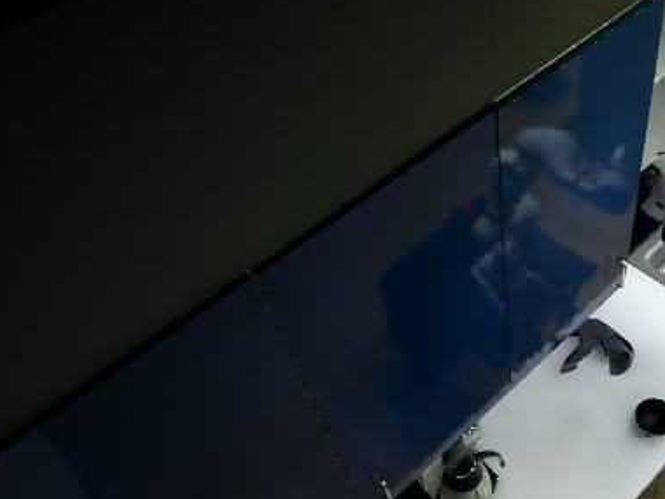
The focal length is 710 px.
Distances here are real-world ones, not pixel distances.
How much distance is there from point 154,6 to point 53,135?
0.15 metres

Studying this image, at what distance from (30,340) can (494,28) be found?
0.70 meters

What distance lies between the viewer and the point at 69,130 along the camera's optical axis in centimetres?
69.9

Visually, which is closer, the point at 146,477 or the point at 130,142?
the point at 130,142

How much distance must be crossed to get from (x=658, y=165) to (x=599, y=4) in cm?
70.8

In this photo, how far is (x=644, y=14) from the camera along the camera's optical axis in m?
1.16

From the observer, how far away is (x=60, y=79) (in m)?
0.67

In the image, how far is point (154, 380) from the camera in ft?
3.01

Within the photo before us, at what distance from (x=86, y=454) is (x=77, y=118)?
0.43 m

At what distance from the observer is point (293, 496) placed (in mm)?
1274

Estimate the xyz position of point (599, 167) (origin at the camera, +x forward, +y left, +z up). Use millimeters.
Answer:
(1348, -528, 163)

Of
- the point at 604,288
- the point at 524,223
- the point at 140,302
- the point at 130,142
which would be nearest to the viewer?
the point at 130,142

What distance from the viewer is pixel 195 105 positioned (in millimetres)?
763

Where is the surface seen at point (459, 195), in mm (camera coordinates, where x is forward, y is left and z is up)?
(1106, -202, 86)

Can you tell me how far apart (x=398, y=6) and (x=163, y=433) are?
0.62m

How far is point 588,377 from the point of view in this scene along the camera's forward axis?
7.350 ft

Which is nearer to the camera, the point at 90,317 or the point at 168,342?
the point at 90,317

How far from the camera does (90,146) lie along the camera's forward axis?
0.72 metres

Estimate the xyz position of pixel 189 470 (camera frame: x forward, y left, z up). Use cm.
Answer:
(105.5, 19.7, -31.1)

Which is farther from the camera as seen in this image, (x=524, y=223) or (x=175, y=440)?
(x=524, y=223)

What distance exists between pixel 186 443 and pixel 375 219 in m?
0.40

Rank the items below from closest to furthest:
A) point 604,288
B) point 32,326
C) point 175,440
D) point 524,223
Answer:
point 32,326 < point 175,440 < point 524,223 < point 604,288

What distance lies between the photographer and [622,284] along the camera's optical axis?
1.69 meters
